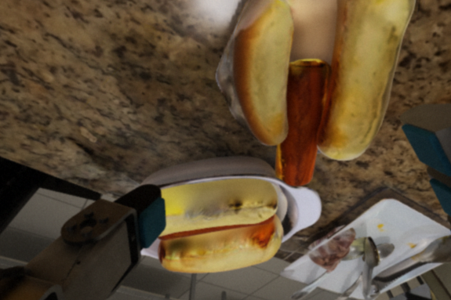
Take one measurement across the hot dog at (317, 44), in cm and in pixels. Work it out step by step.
True size ~ 10.3 cm
Edge pixels: (236, 22), (395, 65)
Size in pixels = sqrt((395 - 236)**2 + (65 - 22)**2) = 165 px
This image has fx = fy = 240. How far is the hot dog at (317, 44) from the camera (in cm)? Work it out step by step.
Distance from the camera = focal length * true size / size in pixels = 240 * 10.3 / 165 = 15.0 cm
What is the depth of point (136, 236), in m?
0.118
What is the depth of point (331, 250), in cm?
35.2
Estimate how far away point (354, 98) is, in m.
0.165
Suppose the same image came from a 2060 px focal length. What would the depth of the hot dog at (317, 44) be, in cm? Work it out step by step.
Distance from the camera = focal length * true size / size in pixels = 2060 * 10.3 / 165 = 128.6 cm
